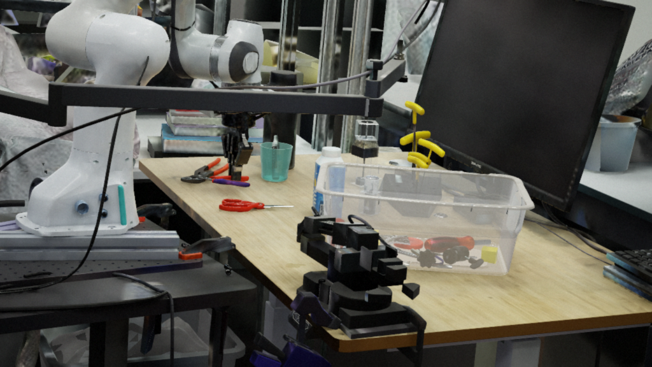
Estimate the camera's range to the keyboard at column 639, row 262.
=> 7.2 feet
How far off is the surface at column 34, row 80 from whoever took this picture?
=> 11.2 feet
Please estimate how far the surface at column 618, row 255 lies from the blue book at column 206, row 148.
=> 4.0 feet
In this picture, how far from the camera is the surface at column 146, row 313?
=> 6.5 feet
